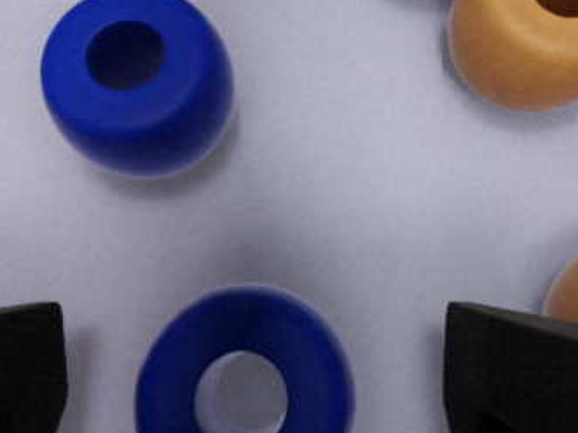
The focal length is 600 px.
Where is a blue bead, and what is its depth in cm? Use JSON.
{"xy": [313, 419], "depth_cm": 6.9}
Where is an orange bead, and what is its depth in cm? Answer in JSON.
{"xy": [526, 4], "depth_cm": 8.8}
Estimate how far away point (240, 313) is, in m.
0.07
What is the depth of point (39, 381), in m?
0.07
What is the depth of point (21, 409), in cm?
6.7
